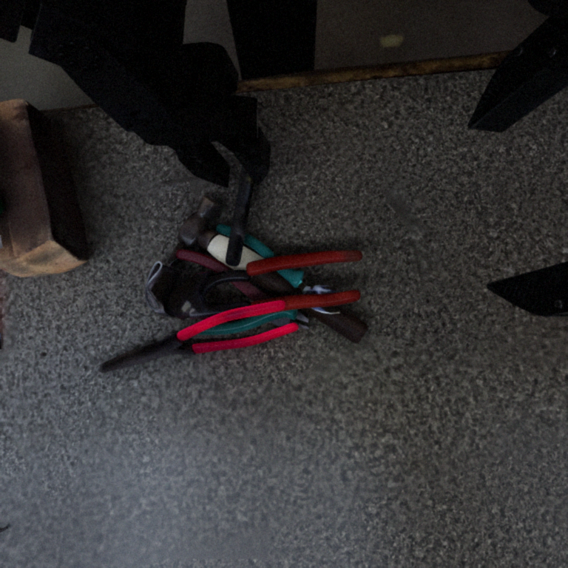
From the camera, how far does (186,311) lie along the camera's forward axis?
438 mm

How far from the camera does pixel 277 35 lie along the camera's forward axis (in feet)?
2.52

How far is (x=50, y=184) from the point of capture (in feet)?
1.48

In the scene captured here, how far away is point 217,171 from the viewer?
1.496ft

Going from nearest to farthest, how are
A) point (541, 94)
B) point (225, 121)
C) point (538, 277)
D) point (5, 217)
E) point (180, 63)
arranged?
point (538, 277), point (541, 94), point (180, 63), point (225, 121), point (5, 217)

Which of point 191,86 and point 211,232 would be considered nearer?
point 191,86

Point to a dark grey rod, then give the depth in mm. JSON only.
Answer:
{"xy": [242, 211], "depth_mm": 469}

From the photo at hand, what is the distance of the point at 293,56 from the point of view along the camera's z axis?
2.694 ft

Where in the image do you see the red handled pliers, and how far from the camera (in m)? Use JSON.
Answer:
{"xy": [205, 259], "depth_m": 0.463}

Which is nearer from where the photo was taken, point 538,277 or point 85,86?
point 538,277

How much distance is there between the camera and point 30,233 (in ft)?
1.40

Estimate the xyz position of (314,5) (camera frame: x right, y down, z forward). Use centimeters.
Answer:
(5.0, -45.8, 71.4)

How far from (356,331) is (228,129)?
9.11 inches

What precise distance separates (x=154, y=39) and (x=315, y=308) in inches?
10.49

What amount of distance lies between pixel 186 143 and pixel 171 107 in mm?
77

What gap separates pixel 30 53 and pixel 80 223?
289 mm

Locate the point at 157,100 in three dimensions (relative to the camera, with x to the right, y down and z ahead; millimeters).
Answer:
(-77, -112, 267)

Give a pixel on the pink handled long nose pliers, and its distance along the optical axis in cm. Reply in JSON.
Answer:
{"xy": [172, 346], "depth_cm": 45.0}

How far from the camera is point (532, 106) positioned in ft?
0.87

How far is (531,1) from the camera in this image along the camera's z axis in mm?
101
